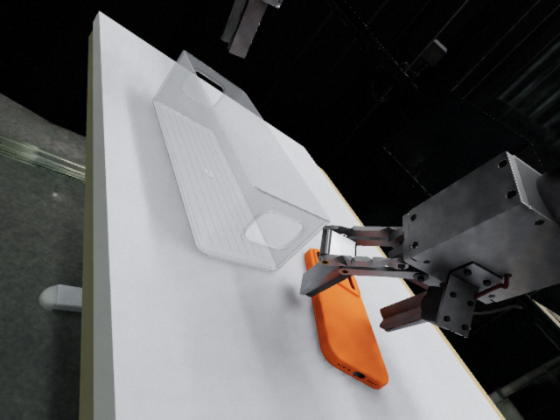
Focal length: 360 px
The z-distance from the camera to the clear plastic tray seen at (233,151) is 27.7 cm.
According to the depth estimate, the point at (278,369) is 24.6 cm from the camera.
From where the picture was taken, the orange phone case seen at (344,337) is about 31.4 cm away.
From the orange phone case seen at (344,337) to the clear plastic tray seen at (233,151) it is 18.6 cm.
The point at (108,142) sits 30.7 cm from the camera.
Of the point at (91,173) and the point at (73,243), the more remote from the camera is the point at (73,243).
